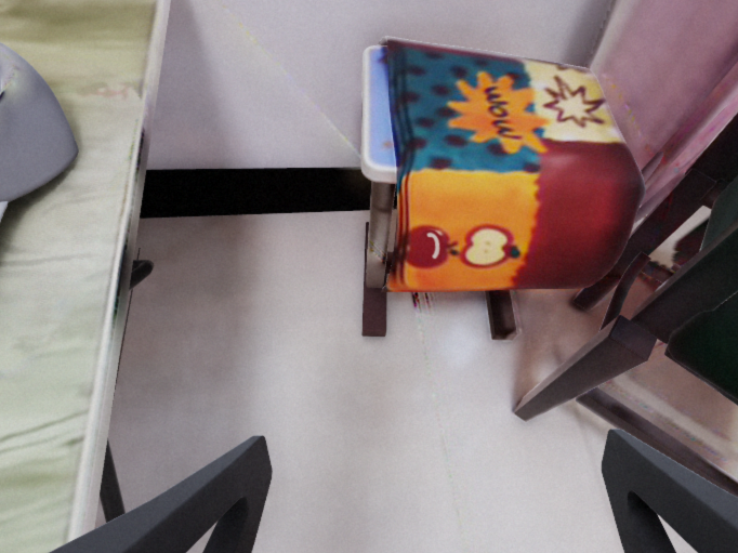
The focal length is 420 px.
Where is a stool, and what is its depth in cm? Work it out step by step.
Pixel: (374, 239)
Edge pixels: (379, 45), (379, 336)
Size in the image = 336 - 45 = 291 px
Real size: about 47.9 cm
Depth = focal length * real size / size in the image = 420 * 47.9 / 291 = 69.1 cm
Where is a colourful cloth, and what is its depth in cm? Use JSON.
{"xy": [545, 179], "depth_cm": 50.0}
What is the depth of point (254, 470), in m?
0.104
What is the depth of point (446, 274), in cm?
54.3
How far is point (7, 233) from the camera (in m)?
0.298
